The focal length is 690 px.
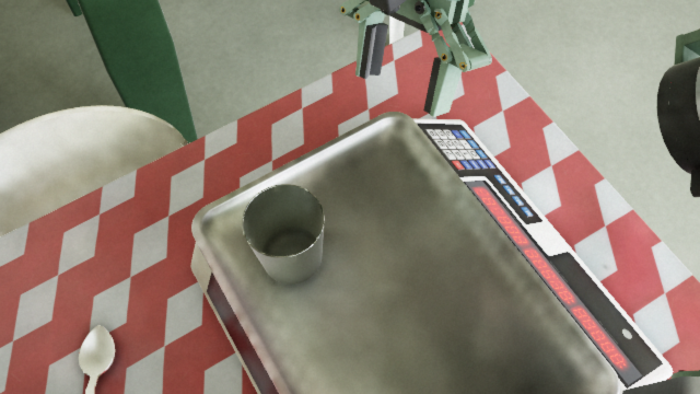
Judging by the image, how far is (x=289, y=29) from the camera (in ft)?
6.156

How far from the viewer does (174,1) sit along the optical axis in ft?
6.359

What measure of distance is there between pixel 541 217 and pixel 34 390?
21.43 inches

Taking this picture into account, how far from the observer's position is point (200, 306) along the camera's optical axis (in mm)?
717

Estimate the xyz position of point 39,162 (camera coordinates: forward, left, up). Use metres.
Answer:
(0.868, 0.392, 0.044)

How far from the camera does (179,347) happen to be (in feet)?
2.285

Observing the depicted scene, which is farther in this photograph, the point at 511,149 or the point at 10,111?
the point at 10,111

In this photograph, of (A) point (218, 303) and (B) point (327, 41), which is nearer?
(A) point (218, 303)

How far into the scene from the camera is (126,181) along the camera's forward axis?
0.793m

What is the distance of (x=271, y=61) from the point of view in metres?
1.823

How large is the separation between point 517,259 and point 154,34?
1.006 m

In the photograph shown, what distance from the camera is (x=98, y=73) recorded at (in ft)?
5.973

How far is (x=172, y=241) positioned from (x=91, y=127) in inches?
8.52

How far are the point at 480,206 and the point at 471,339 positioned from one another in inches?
4.85

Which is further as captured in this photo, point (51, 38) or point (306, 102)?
point (51, 38)

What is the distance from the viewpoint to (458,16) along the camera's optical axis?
1.849 ft

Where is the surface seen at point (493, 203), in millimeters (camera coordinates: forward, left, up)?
(690, -144, -6)

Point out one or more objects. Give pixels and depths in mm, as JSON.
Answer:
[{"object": "steel spoon", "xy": [94, 359], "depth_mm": 687}, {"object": "steel cup", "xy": [270, 217], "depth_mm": 610}]
